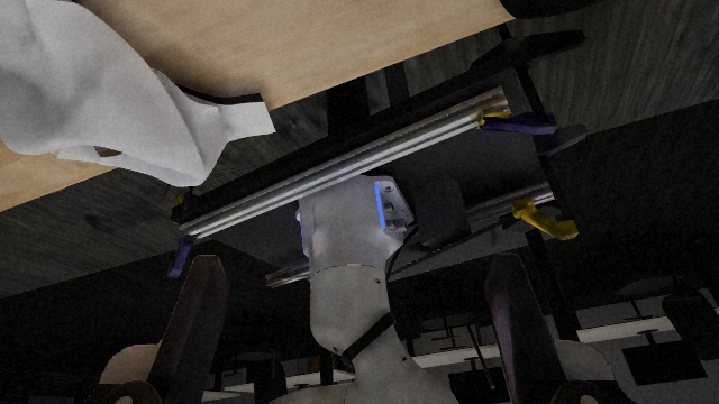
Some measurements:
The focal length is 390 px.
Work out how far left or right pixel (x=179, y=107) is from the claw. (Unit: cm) left: 19.1 cm
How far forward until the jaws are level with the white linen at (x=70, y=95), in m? 0.261 m
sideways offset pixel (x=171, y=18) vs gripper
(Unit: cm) left: 18.1 cm
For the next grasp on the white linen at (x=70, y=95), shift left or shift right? left
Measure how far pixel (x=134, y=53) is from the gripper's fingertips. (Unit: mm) 352 mm
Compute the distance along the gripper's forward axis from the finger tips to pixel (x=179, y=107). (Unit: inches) 11.0 in
